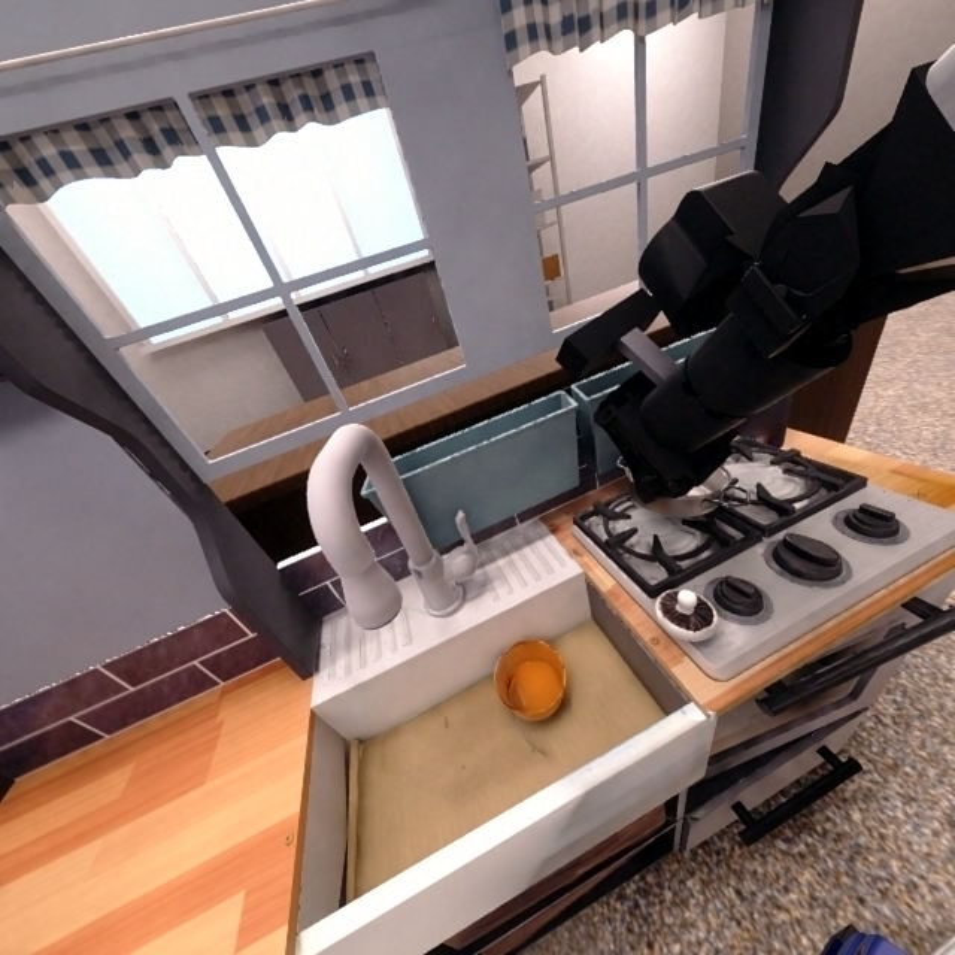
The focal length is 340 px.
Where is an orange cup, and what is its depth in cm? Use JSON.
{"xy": [520, 669], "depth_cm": 40.8}
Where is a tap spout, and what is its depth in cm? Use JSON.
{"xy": [373, 600], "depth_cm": 21.8}
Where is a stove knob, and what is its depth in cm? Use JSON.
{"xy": [751, 603], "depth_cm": 28.4}
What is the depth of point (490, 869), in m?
0.254
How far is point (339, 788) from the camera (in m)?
0.335
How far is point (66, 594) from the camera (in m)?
0.301
